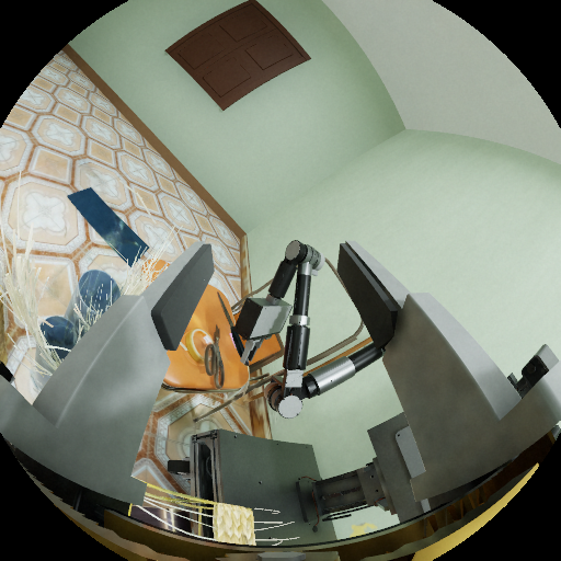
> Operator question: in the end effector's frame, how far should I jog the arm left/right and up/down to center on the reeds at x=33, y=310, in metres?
It's 0.259 m left and 0.055 m down.
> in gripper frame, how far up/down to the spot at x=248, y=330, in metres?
The gripper should go 0.277 m down.
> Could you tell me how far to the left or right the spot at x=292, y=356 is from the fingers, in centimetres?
Just about 3.2 cm right.
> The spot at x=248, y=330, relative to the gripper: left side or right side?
From what I can see, left.
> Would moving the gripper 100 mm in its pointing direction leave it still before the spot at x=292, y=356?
yep
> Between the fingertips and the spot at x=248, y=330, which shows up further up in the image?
The fingertips are further up in the image.
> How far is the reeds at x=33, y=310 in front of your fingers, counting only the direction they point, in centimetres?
About 2.0 cm.
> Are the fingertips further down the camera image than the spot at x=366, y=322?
Nope.
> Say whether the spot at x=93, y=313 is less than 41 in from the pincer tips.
yep
